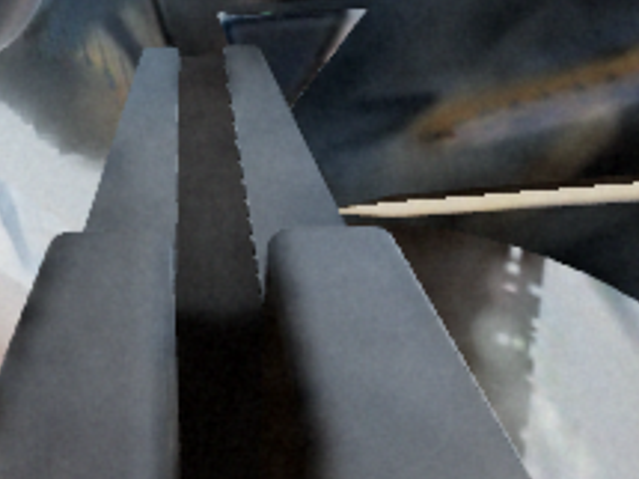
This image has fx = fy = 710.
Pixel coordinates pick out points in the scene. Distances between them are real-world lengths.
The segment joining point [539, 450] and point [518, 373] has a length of 0.009 m.
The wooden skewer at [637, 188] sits 0.089 m from the camera.
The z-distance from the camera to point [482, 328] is 0.090 m.
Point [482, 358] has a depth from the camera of 0.087 m.
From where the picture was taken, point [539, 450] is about 0.080 m away.
